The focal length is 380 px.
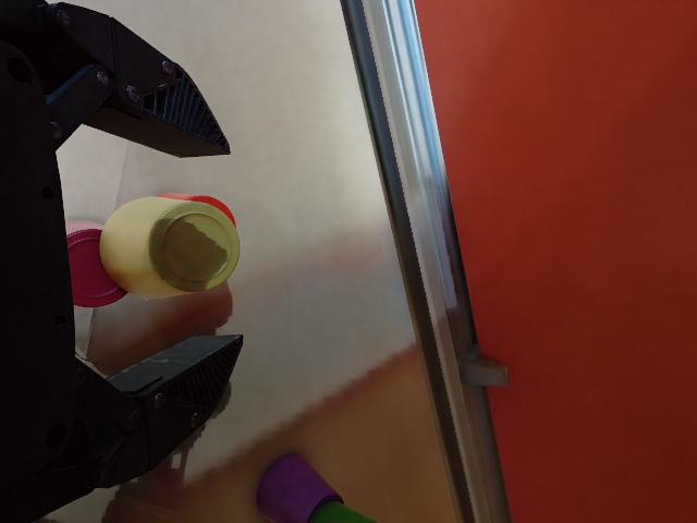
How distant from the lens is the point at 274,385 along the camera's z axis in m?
0.444

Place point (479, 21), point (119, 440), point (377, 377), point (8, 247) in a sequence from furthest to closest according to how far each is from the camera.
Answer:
point (377, 377), point (479, 21), point (119, 440), point (8, 247)

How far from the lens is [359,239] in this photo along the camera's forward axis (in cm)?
52.9

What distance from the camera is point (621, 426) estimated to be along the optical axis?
47.8 cm

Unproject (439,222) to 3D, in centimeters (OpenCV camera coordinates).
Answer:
(13.7, -5.8, 56.9)

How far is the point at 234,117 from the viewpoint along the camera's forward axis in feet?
1.328

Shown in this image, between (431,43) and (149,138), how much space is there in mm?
448

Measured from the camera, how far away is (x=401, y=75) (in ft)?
1.669

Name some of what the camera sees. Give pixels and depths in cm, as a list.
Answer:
- purple plastic cup [296, 481]: 41.4 cm
- yellow plastic cup [157, 264]: 20.7 cm

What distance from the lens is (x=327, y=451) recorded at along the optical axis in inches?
19.60

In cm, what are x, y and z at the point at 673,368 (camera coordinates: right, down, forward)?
(35.8, 11.8, 41.5)

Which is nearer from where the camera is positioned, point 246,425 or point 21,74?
point 21,74

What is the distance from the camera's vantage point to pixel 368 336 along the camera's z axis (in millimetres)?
544

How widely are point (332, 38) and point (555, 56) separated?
26.7 centimetres

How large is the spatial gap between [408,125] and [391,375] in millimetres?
367

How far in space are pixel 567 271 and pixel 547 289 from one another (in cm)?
3.7

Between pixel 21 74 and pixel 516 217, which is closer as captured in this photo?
pixel 21 74

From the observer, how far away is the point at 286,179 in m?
0.449
